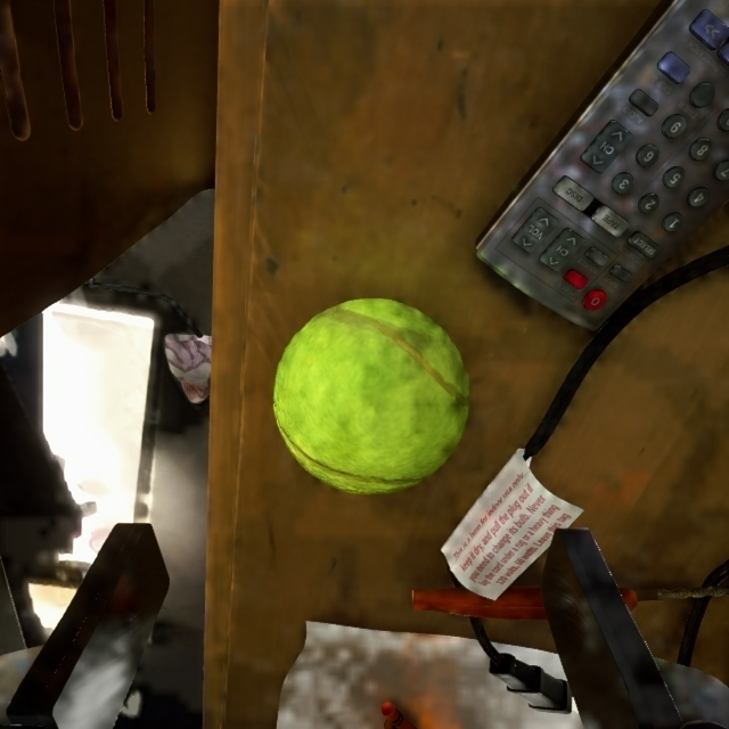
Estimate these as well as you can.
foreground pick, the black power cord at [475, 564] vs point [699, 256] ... Point [699, 256]
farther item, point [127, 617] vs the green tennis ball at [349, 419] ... The green tennis ball at [349, 419]
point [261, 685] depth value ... 31.5 centimetres
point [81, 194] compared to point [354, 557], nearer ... Point [354, 557]
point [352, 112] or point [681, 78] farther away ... Point [352, 112]
